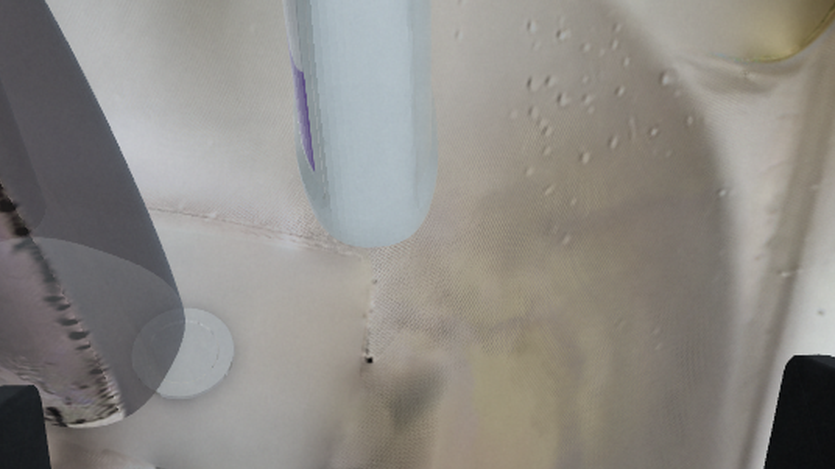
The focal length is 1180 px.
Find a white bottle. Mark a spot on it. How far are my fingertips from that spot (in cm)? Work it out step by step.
Where the fingertips would meet: at (405, 446), depth ≈ 8.9 cm
White bottle: at (360, 120), depth ≈ 29.5 cm
Ahead = object depth - fingertip depth = 29.5 - 8.9 = 20.6 cm
Right of the fingertips ≈ 0.0 cm
Down from the fingertips ≈ -5.8 cm
Distance = √(ahead² + right² + down²) = √(20.6² + 0.0² + (-5.8)²) = 21.4 cm
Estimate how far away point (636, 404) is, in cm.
41.2
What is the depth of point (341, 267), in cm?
60.4
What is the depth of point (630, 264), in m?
0.448
